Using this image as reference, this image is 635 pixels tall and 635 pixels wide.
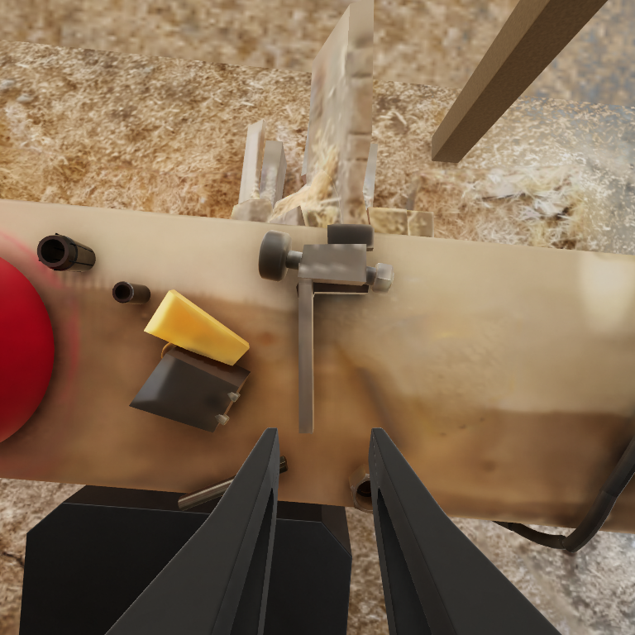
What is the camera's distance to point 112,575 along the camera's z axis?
0.60 m

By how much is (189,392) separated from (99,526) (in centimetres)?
67.7

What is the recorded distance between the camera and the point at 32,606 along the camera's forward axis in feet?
1.95

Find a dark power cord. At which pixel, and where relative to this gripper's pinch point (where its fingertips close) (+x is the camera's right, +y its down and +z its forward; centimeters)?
(570, 544), offset (11.9, 7.1, 5.8)

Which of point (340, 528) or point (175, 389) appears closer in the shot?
point (175, 389)

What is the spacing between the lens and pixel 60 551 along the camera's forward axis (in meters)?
0.60

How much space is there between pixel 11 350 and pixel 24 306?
0.072 ft

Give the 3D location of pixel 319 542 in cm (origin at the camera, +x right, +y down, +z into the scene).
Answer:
(0.4, 41.7, 59.7)

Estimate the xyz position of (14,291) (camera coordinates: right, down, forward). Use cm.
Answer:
(-13.1, -1.1, 14.0)

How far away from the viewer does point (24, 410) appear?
0.14m

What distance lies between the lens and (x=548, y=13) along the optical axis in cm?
42.2

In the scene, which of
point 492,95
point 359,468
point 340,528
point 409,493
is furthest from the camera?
point 340,528

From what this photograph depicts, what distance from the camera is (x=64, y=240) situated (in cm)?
13.8

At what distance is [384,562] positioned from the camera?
0.254ft

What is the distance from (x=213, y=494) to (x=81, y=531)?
66.9 cm

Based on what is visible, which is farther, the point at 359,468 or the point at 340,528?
the point at 340,528

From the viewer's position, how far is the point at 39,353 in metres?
0.14

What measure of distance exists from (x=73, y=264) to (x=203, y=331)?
0.214 feet
